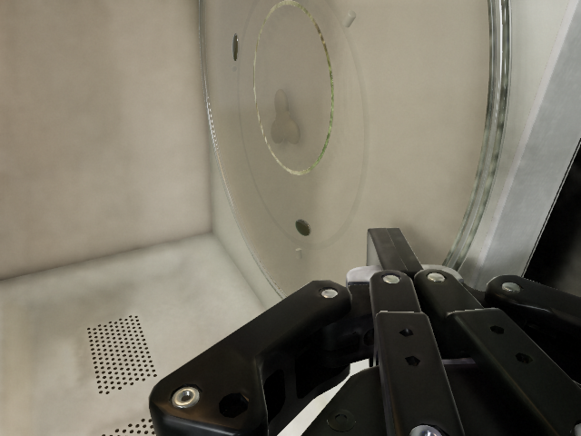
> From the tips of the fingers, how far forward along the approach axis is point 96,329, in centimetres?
11.9 cm.
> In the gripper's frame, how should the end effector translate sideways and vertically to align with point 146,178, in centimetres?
Left: 16.0 cm, down: 3.1 cm.
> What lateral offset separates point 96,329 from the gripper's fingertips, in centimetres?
Left: 18.4 cm.
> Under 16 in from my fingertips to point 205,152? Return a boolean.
True
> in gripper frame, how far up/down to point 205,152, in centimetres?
Down: 1.3 cm.
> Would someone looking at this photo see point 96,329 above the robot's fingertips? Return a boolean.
False.
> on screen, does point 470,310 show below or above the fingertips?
Below.
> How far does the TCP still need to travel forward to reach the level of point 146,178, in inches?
7.9 in.
